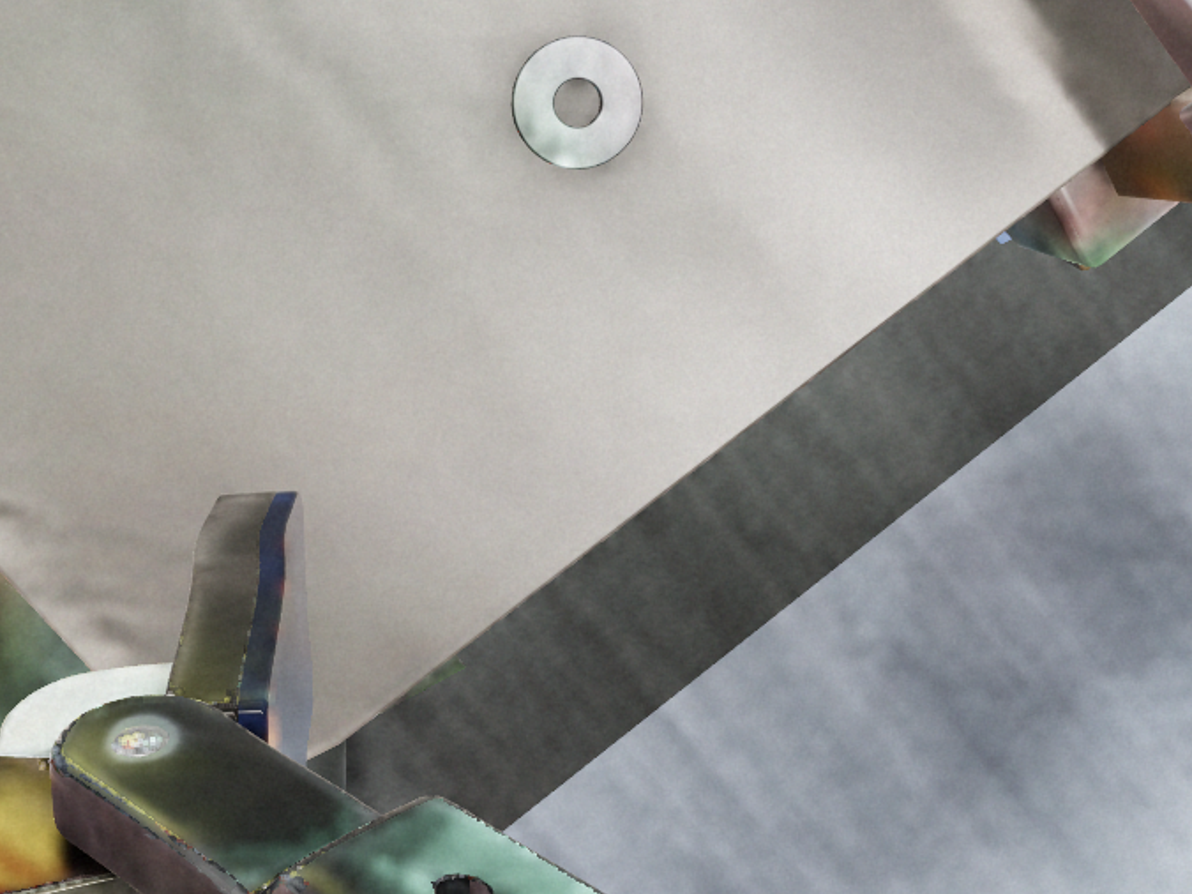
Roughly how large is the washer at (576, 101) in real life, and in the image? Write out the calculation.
Actual size: about 1.9 cm
Opposite edges: (576, 35), (576, 169)
Size in pixels = 169 - 35 = 134 px
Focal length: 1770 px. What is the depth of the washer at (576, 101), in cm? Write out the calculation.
Distance = focal length * actual size / size in pixels = 1770 * 1.9 / 134 = 25.1 cm
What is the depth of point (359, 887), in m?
0.090
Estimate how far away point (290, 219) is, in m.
0.261
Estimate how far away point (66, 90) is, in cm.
25.7
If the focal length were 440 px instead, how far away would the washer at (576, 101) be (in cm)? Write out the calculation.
Distance = focal length * actual size / size in pixels = 440 * 1.9 / 134 = 6.2 cm
